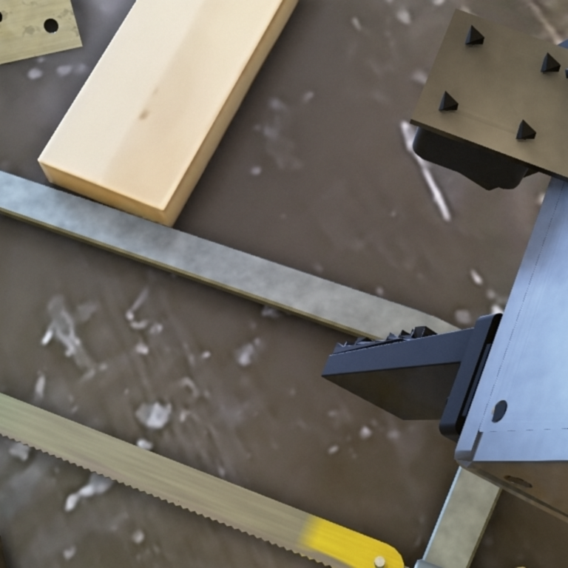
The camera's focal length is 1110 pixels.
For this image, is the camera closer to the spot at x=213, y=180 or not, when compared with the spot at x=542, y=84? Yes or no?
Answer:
no
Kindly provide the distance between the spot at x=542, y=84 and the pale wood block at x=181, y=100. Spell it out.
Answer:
twenty-one centimetres
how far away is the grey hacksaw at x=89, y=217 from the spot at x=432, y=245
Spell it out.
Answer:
twelve centimetres
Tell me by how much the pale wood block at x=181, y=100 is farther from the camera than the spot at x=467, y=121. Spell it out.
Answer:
nineteen centimetres
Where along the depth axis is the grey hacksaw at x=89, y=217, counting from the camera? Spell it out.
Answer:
forty centimetres
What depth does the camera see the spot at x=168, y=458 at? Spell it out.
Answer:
thirty-five centimetres
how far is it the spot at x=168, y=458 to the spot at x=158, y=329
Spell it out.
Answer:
five centimetres
